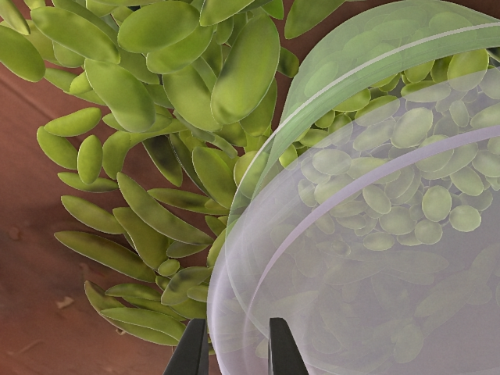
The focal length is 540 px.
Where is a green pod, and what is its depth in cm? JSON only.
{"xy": [158, 215], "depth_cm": 18.9}
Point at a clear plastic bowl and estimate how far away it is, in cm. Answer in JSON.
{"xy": [420, 23], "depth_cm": 13.1}
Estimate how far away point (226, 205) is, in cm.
19.5
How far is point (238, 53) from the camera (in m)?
0.140
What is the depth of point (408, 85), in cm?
15.5
